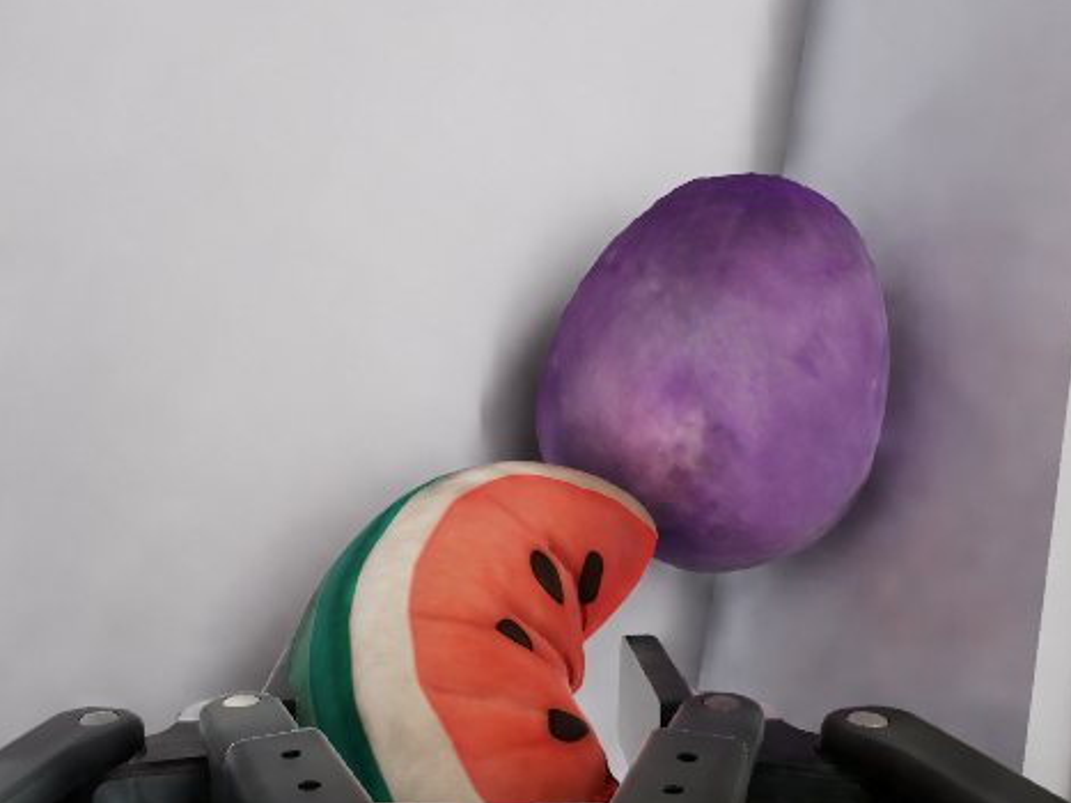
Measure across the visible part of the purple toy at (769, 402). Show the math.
True size ≈ 6.9 cm
Endpoints: (599, 254), (864, 485)
Apparent size = √((864 - 599)² + (485 - 254)²) = 352 px
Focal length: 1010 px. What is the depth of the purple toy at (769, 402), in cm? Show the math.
Depth = focal length × true size / apparent size = 1010 × 6.9 / 352 = 19.8 cm
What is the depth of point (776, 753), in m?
0.139
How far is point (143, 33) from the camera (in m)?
0.212
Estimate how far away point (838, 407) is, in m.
0.189
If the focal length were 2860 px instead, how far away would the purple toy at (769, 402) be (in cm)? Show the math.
Depth = focal length × true size / apparent size = 2860 × 6.9 / 352 = 56.1 cm
